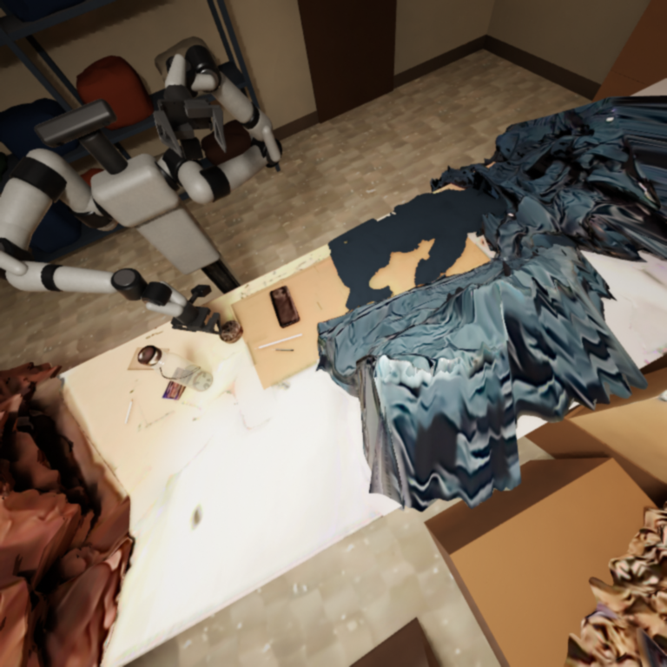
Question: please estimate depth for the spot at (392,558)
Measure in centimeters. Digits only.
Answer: 138.4

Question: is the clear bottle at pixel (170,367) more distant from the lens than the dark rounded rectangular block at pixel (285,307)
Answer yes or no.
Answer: No

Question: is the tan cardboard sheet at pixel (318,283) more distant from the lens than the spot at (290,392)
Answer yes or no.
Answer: Yes

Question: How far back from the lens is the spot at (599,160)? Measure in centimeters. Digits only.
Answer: 85.2

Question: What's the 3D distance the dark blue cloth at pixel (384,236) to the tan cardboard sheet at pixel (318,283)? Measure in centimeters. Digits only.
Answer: 31.6

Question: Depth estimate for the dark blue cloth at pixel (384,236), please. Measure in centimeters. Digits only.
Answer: 107.2

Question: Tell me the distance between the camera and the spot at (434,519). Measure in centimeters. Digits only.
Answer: 136.4

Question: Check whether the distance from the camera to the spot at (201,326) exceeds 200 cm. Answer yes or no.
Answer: No

